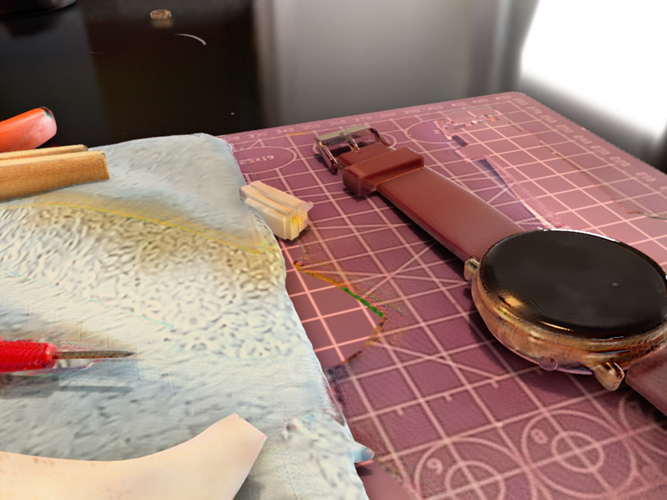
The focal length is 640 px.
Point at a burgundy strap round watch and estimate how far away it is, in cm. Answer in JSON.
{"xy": [589, 329], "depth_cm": 11.9}
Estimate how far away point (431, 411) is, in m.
0.119
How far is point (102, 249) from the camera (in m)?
0.157
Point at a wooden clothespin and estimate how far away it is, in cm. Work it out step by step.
Location: (55, 163)
Edge pixels: (47, 148), (54, 188)
Size in pixels = √((54 − 47)² + (188 − 148)²) = 41 px
Real size ≈ 1.2 cm
Depth = focal length × real size ÷ size in pixels = 640 × 1.2 ÷ 41 = 18.7 cm
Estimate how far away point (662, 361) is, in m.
0.120
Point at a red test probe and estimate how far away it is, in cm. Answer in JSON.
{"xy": [9, 358], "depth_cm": 11.6}
